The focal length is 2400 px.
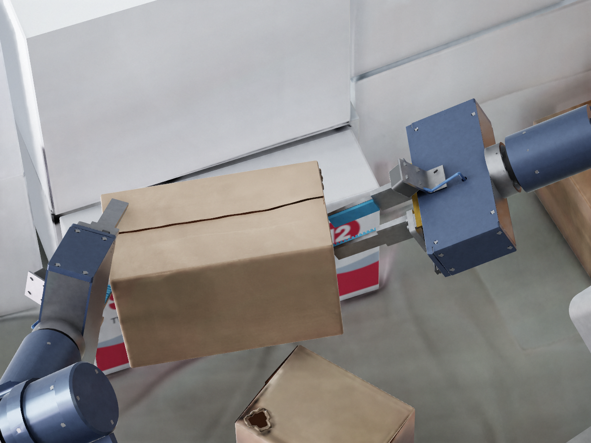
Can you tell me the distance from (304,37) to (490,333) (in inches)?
16.70

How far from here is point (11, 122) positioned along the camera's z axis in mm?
2455

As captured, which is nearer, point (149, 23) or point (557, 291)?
point (149, 23)

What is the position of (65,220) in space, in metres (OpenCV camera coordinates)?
(-0.241, -0.001, 2.523)

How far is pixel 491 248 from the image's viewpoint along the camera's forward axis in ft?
7.28

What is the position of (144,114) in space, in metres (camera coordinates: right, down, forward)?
(-0.154, -0.109, 2.452)

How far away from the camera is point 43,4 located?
7.632 feet

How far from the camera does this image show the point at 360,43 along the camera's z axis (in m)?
2.55

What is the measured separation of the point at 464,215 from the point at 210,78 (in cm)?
35.9

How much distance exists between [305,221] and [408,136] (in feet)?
0.45

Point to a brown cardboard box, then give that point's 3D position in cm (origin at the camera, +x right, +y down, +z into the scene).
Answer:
(185, 291), at (-10.4, 6.7, 227.0)

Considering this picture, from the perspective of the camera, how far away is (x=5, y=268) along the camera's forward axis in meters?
2.62

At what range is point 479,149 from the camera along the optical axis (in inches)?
88.92

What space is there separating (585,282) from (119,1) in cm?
67.6

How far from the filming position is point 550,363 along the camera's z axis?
2.63 m

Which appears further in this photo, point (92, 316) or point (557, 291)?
point (557, 291)

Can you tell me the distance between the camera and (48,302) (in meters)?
2.15

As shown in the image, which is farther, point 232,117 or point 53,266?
point 232,117
